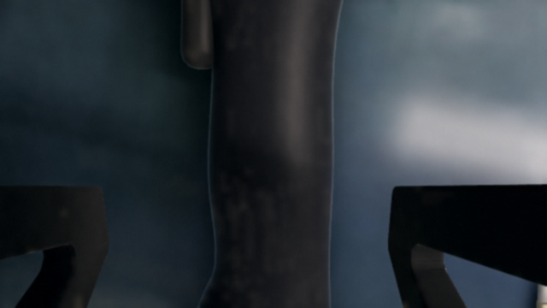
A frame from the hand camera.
(1) Compute the norm of the vector from the surface at (273, 287) to the surface at (96, 55). A rough figure will do.
Solution: around 10 cm
(2) Is the separation between the surface at (328, 56) and the camera under 20 cm?
Solution: yes
(3) Find the distance between the surface at (182, 204) and the surface at (328, 56). A rough figure will do.
Solution: around 8 cm
(4) The surface at (165, 177) — depth? A rough figure will do.
Solution: around 16 cm
(5) Distance of the surface at (96, 55) from the lens? A rough figure will do.
Solution: around 15 cm
